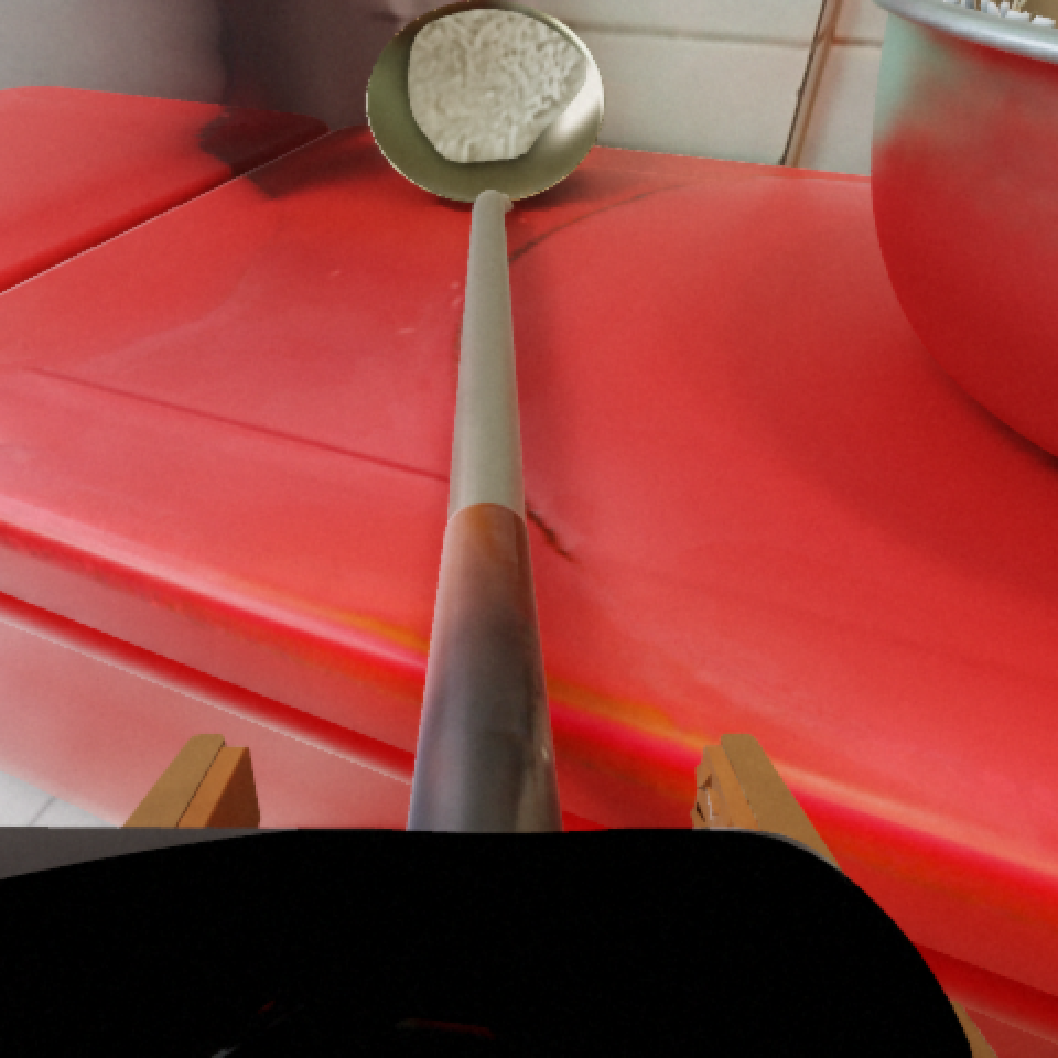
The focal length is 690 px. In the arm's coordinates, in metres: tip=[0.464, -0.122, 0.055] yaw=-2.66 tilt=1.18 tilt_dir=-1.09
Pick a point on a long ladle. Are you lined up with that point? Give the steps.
Long ladle: pixel (481, 743)
Where the gripper would land if lowered vertically: (479, 887)
Error right in the picture ≈ 0.000 m
Error up in the picture ≈ 0.026 m
Picture right, in the arm's axes = (cos(yaw), sin(yaw)) = (cos(-2.66), sin(-2.66)) = (-0.886, -0.463)
Picture up, in the arm's axes = (-sin(yaw), cos(yaw)) = (0.463, -0.886)
Move = error right · picture right + error up · picture up = 0.000 · (-0.886, -0.463) + 0.026 · (0.463, -0.886) = (0.012, -0.023) m
Target = tip + move = (0.464, -0.122) + (0.012, -0.023) = (0.476, -0.145) m
Length of the move = √(0.012² + (-0.023)²) = 0.026 m
Lined up (within 0.02 m)? 0.026 ≥ 0.02, so no
